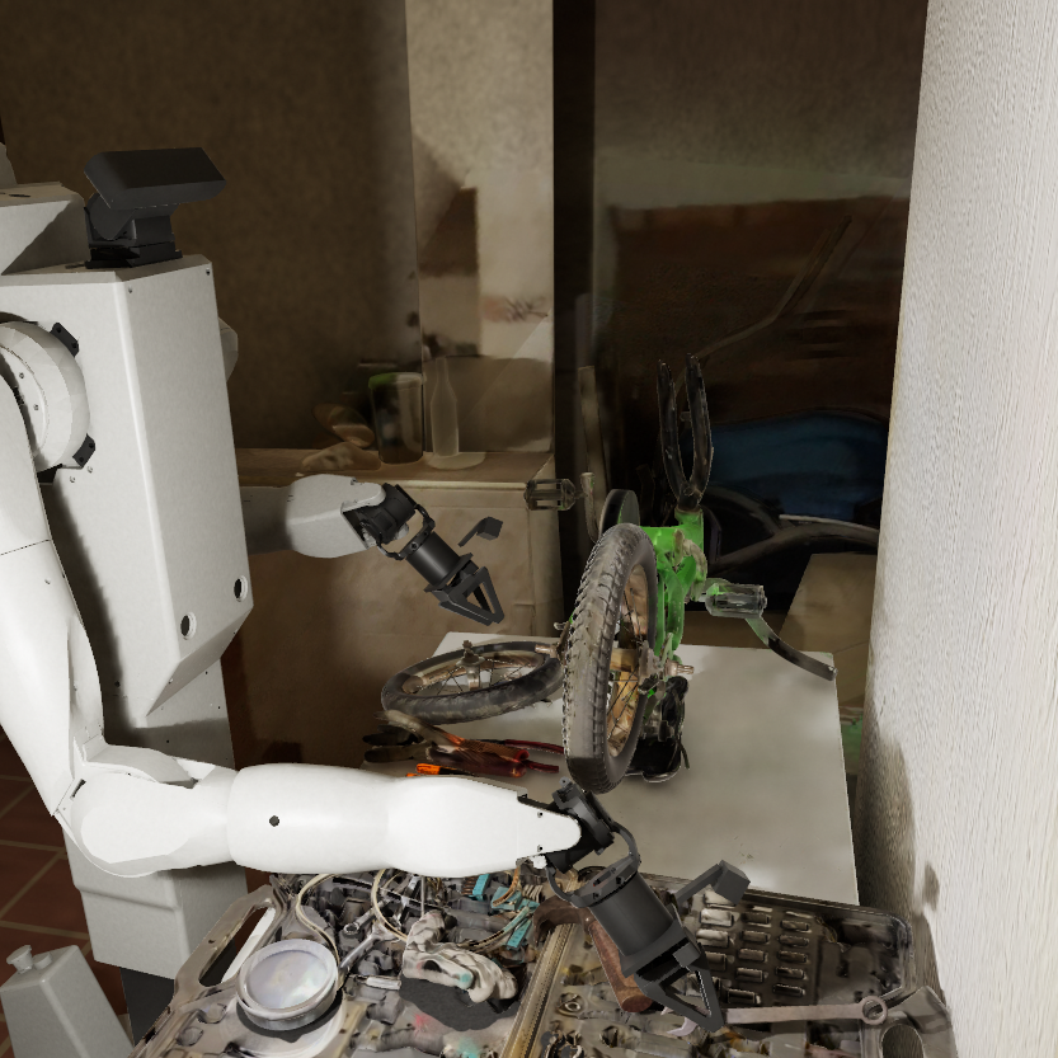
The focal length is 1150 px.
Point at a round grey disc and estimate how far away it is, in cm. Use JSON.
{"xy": [290, 988], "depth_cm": 114.6}
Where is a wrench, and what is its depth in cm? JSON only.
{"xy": [775, 1012], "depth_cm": 102.8}
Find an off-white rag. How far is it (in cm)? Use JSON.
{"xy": [474, 973], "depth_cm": 110.6}
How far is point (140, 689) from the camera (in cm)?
130.8
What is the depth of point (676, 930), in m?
1.006
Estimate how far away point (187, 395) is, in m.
1.251
